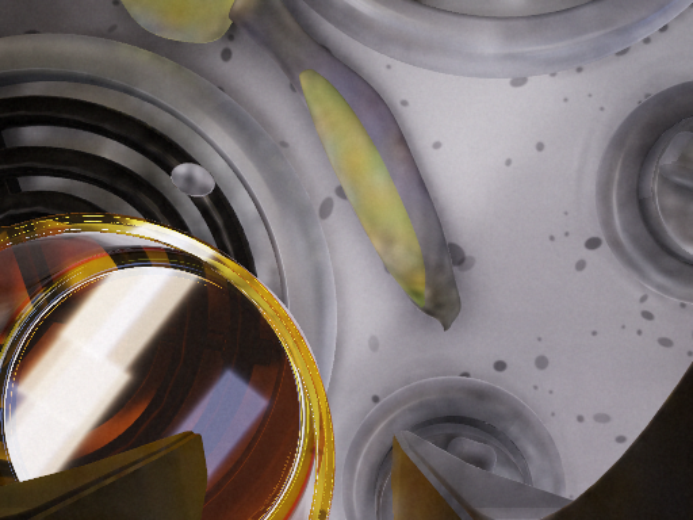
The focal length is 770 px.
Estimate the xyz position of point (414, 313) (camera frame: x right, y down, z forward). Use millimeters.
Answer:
(17, 13, 188)

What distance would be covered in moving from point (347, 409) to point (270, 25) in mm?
95

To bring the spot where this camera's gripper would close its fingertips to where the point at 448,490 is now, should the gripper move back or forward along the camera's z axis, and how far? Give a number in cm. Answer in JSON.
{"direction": "back", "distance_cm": 5.3}

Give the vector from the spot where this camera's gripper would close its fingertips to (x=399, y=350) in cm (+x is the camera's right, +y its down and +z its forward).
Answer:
(2.1, -1.0, 6.0)

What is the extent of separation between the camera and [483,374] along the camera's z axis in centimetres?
18.8

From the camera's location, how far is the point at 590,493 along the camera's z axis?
36mm

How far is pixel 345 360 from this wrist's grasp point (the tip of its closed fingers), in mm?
61

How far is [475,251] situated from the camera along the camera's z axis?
18.8 cm

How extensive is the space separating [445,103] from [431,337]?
0.058m

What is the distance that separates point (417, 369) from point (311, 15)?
9.1 centimetres

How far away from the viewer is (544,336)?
0.613ft

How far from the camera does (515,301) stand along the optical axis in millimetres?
187

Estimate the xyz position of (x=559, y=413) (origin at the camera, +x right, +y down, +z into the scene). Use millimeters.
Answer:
(52, 37, 187)

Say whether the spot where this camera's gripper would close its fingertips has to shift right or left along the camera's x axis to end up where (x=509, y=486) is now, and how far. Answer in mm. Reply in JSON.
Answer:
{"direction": "right", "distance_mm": 24}

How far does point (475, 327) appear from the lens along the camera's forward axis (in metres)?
0.188

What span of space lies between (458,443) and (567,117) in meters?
0.083

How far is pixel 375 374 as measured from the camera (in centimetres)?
18.9

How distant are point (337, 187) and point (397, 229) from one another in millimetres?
21

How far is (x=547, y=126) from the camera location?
0.187 m

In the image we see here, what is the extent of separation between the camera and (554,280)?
18.7cm

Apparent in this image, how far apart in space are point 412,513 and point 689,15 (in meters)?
0.147

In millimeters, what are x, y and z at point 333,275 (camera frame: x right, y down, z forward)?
(-3, 4, 189)
